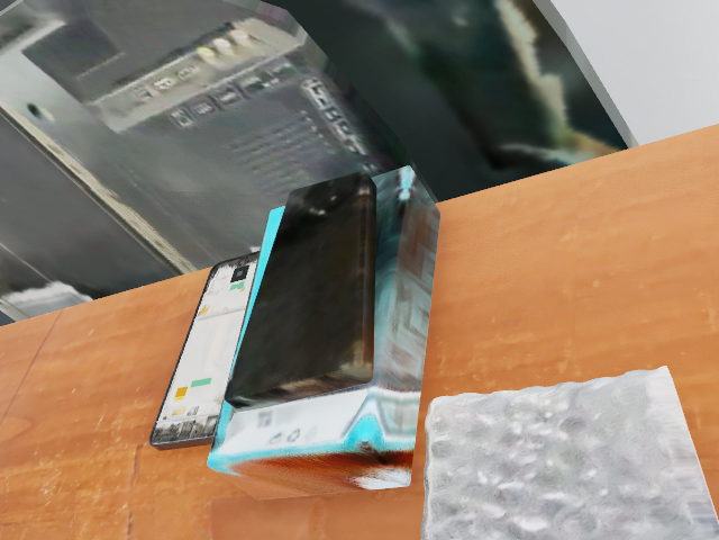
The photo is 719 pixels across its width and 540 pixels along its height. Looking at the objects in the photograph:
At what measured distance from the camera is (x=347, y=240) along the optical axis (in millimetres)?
395

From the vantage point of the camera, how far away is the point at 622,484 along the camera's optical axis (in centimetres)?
20.5

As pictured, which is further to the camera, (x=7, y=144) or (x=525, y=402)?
(x=7, y=144)

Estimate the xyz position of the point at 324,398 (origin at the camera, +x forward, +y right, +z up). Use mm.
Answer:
(345, -18, -64)

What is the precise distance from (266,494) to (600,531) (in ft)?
0.74

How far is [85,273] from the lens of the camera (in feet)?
2.21

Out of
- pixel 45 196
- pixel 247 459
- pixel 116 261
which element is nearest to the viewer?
pixel 247 459

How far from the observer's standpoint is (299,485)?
0.37m

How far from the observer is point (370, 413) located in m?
0.33

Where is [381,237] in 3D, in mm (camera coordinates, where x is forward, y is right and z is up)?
(407, 13, 19)

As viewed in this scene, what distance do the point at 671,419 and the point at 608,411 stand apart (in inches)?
0.74

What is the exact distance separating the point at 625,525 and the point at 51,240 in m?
0.58

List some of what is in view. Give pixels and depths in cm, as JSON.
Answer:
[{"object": "black rectangular slab", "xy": [322, 303], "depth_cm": 37.2}]

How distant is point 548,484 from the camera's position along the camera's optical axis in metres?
0.22

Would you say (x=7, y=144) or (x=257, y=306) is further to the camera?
(x=7, y=144)

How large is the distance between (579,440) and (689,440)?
0.03 metres

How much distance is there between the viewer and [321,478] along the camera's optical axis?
1.172 feet

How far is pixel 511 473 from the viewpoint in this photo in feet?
0.74
